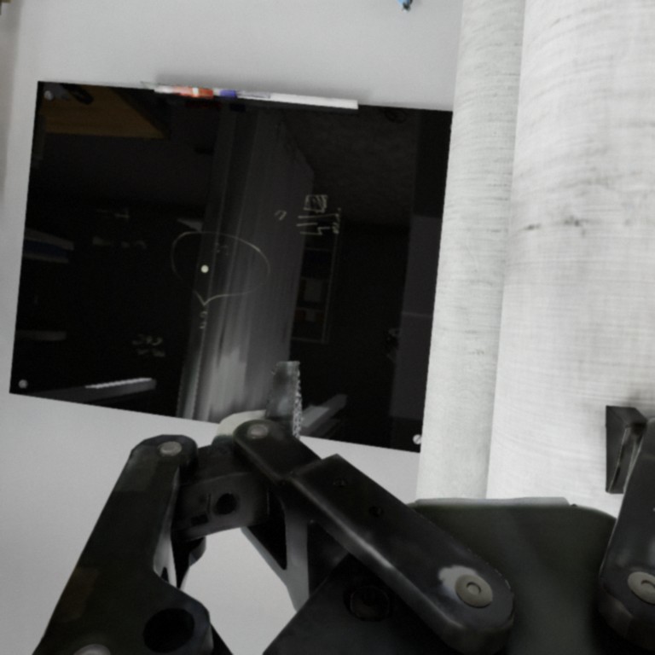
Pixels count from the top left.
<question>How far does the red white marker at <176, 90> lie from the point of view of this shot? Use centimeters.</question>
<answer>approximately 134.1 cm</answer>
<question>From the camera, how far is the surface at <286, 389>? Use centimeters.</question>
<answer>approximately 13.7 cm</answer>
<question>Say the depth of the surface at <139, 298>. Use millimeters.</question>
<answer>approximately 1402 mm</answer>
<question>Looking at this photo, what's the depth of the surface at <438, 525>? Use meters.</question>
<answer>approximately 0.090 m</answer>
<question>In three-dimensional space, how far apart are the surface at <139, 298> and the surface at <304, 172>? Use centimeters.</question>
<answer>approximately 57.2 cm</answer>
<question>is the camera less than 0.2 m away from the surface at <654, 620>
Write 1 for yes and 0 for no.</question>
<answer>1</answer>
